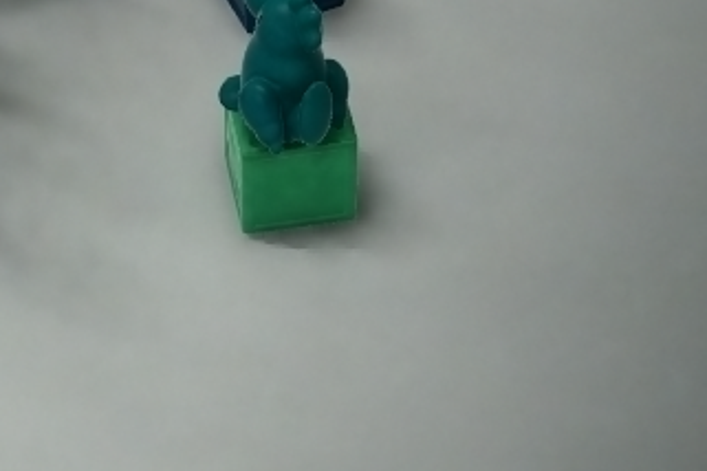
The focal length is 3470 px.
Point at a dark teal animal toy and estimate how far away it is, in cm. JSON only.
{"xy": [291, 84], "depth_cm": 159.5}
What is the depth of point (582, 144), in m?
1.674
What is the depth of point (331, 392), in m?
1.574
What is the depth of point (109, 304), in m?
1.623
